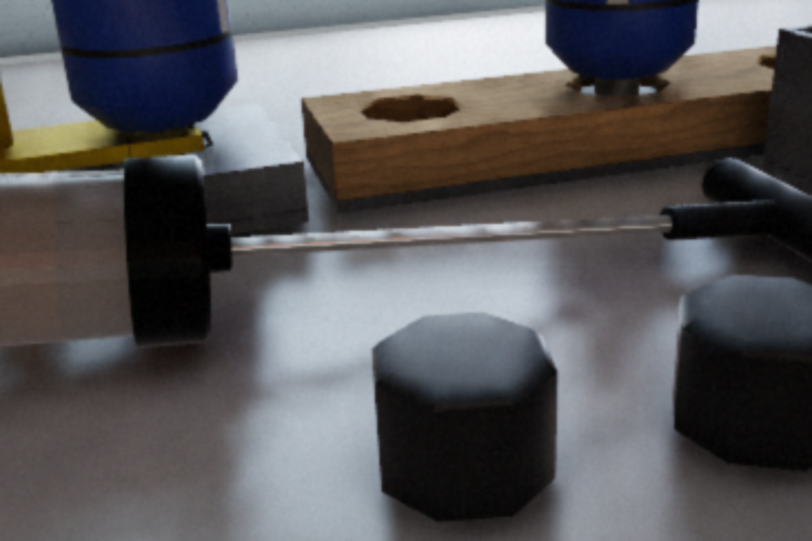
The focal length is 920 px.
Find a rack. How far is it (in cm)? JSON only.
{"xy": [353, 165], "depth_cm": 25.8}
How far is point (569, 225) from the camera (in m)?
0.210
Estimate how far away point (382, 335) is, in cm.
19.6
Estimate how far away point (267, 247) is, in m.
0.194
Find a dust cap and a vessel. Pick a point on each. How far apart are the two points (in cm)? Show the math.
Dust cap: pixel (773, 395), depth ≈ 14.2 cm
Vessel: pixel (644, 1), depth ≈ 26.6 cm
Offset across the image ≈ 9.6 cm
Depth offset = 26.6 − 14.2 = 12.4 cm
Distance = √(offset across the image² + depth offset²) = √(9.6² + 12.4²) = 15.7 cm
